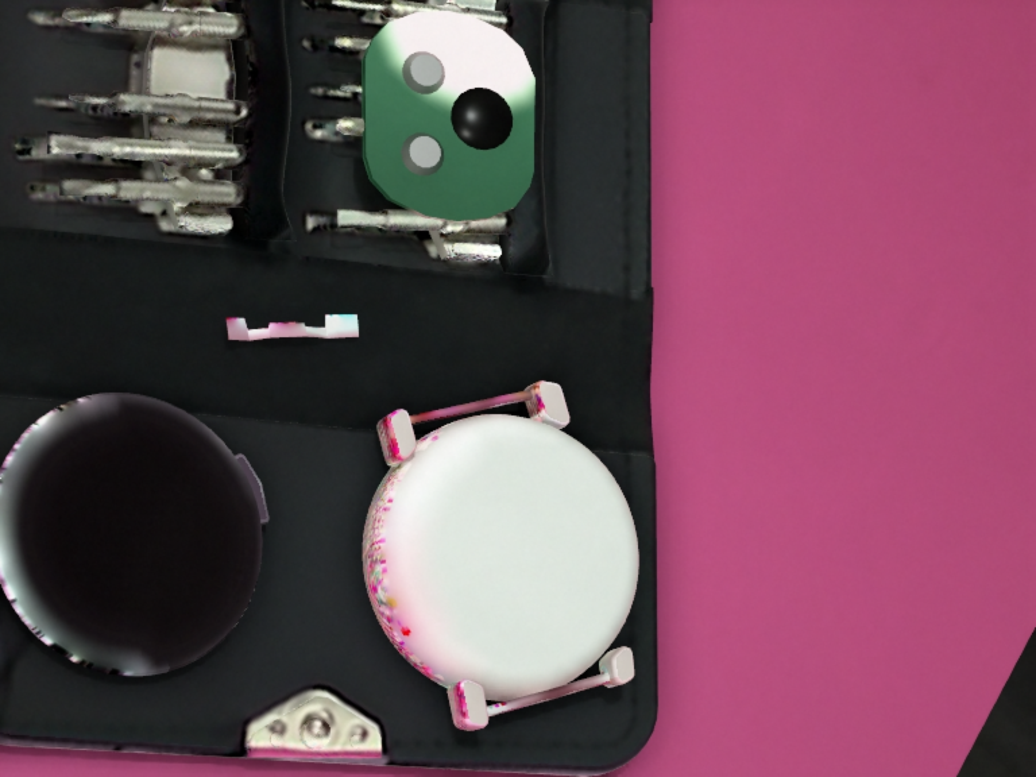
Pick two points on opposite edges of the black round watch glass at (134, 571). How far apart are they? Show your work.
True size ≈ 4.0 cm
Edge pixels: (134, 393), (134, 675)
Apparent size = 675 − 393 = 282 px
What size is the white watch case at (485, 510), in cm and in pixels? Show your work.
True size ≈ 4.5 cm
Edge pixels: (453, 406), (545, 701)
Apparent size = √((545 − 453)² + (701 − 406)²) = 309 px
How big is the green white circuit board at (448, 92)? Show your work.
True size ≈ 3.2 cm
Edge pixels: (448, 10), (448, 220)
Apparent size = 220 − 10 = 210 px
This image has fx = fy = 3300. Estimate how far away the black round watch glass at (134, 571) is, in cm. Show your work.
Distance = focal length × true size ÷ apparent size = 3300 × 4.0 ÷ 282 = 46.8 cm
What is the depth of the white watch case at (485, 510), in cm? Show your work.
Distance = focal length × true size ÷ apparent size = 3300 × 4.5 ÷ 309 = 48.1 cm
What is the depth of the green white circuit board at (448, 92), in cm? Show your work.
Distance = focal length × true size ÷ apparent size = 3300 × 3.2 ÷ 210 = 50.3 cm
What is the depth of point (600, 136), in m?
0.506
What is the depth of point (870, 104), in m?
0.530
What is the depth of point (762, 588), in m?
0.506
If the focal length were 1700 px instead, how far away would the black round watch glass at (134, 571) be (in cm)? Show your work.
Distance = focal length × true size ÷ apparent size = 1700 × 4.0 ÷ 282 = 24.1 cm
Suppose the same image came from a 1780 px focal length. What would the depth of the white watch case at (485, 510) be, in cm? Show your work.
Distance = focal length × true size ÷ apparent size = 1780 × 4.5 ÷ 309 = 25.9 cm
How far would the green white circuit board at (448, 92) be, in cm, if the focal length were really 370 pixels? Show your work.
Distance = focal length × true size ÷ apparent size = 370 × 3.2 ÷ 210 = 5.6 cm
